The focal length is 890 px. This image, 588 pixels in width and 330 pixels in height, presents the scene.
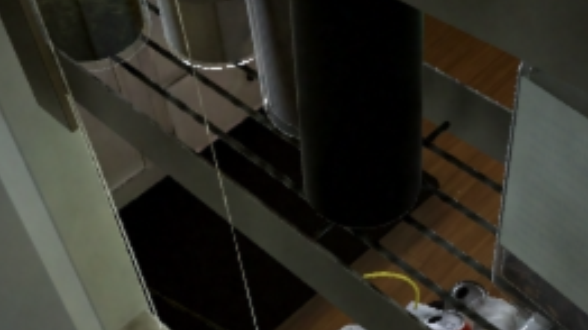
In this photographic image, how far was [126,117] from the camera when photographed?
12.04 inches

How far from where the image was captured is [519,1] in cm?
14.0

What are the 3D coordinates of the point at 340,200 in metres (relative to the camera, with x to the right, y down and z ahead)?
(0.014, 0.011, 0.264)

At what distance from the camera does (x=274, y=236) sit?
0.27m

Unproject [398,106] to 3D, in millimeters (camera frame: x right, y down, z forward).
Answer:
(28, -16, 238)

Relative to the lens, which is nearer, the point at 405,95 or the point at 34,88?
the point at 405,95

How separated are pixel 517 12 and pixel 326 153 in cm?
11.5

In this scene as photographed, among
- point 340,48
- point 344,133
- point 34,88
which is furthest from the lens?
point 34,88

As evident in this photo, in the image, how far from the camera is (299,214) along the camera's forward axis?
6.843 feet

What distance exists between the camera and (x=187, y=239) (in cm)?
207.4

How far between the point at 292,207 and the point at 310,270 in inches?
72.42

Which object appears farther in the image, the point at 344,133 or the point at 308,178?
the point at 308,178

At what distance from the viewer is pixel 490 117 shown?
28.7 centimetres

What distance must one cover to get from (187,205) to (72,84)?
1826mm

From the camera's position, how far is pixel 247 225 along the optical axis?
0.919 feet

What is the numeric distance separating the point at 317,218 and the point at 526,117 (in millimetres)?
1876

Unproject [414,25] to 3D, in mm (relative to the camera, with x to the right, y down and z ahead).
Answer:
(30, -35, 223)

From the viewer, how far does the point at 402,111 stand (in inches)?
9.47

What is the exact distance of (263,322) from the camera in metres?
1.90

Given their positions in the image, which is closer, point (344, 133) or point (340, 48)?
point (340, 48)

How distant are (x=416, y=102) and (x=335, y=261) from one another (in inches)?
1.94

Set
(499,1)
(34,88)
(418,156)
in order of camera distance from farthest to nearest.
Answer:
(34,88) > (418,156) > (499,1)

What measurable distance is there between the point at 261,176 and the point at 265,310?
38.5cm
